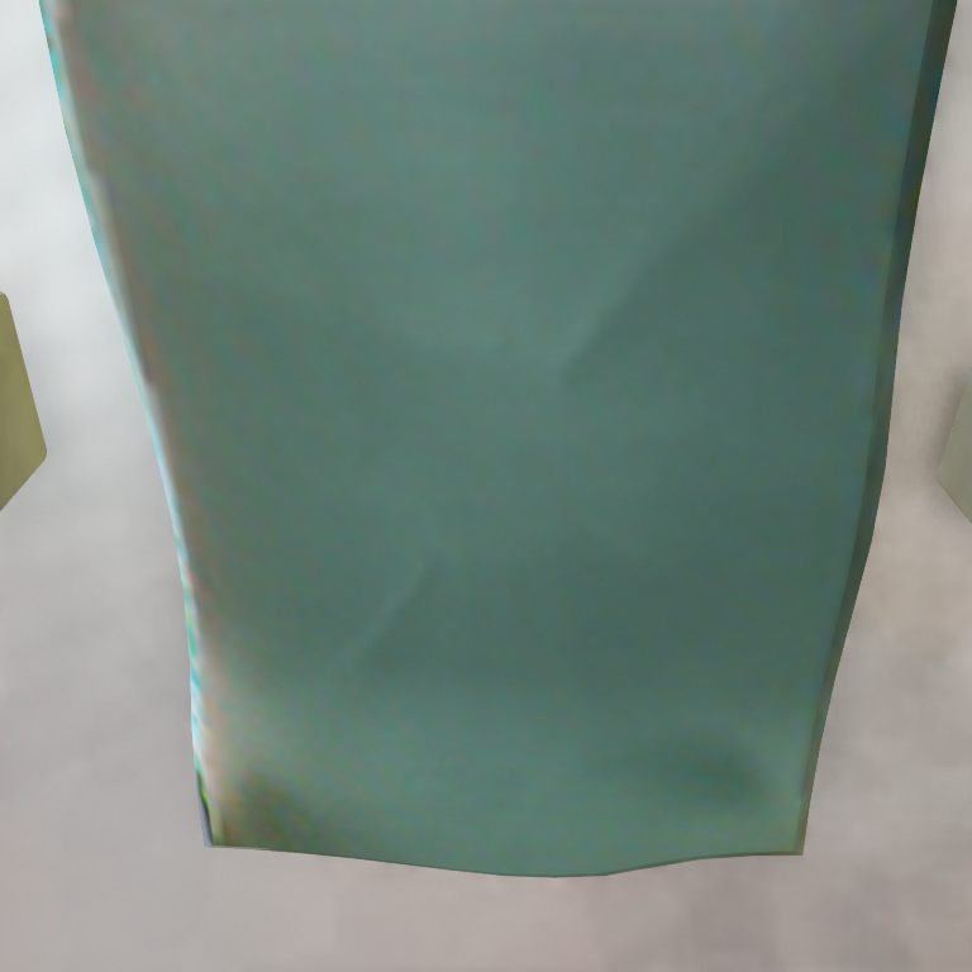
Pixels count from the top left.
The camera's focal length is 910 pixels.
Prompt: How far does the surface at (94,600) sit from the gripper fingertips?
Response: 7.6 centimeters

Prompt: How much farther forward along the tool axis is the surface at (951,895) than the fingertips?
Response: 0.7 centimeters

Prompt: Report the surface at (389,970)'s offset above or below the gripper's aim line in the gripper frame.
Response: down 12.0 centimeters

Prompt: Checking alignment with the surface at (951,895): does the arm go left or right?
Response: right

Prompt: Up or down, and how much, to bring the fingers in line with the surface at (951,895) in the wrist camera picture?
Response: down 8.7 centimeters

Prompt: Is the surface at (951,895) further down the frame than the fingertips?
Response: yes

